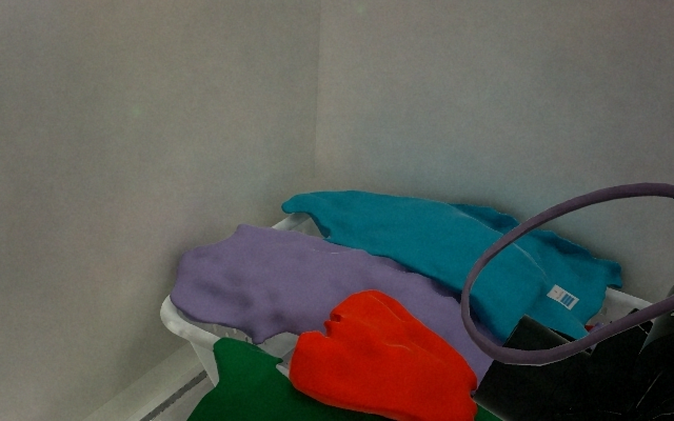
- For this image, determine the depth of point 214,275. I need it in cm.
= 87.5
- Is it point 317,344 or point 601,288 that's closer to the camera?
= point 317,344
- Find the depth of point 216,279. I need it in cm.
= 87.2
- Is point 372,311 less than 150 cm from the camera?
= yes
